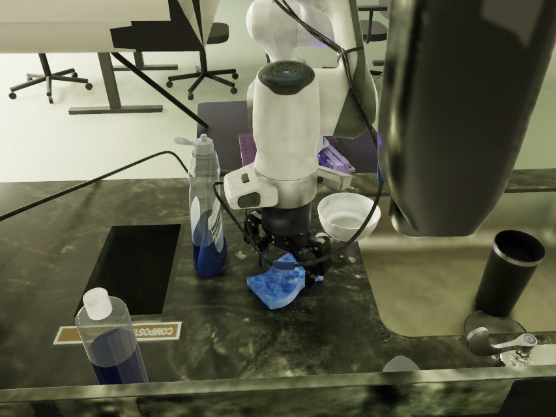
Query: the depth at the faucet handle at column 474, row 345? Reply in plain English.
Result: Looks like 0.551 meters.
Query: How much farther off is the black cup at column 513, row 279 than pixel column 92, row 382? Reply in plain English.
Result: Estimated 0.206 meters.
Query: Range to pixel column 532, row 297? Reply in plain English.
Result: Roughly 0.927 meters from the viewpoint.
